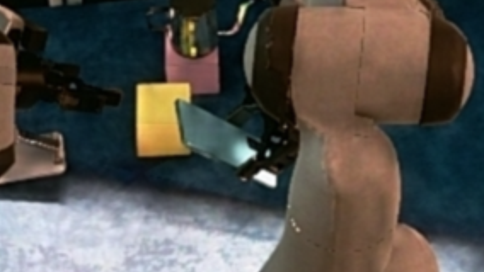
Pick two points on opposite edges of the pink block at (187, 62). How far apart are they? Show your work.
Real size ≈ 7.3 cm
Edge pixels: (165, 62), (218, 62)
Size in pixels = 218 - 165 = 53 px
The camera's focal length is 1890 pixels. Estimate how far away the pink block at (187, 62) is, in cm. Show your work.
Depth = focal length · real size / size in pixels = 1890 · 7.3 / 53 = 260.3 cm
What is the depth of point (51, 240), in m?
2.499
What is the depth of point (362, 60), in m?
1.776
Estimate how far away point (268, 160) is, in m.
2.343
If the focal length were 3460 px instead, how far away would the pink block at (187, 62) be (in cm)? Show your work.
Depth = focal length · real size / size in pixels = 3460 · 7.3 / 53 = 476.6 cm
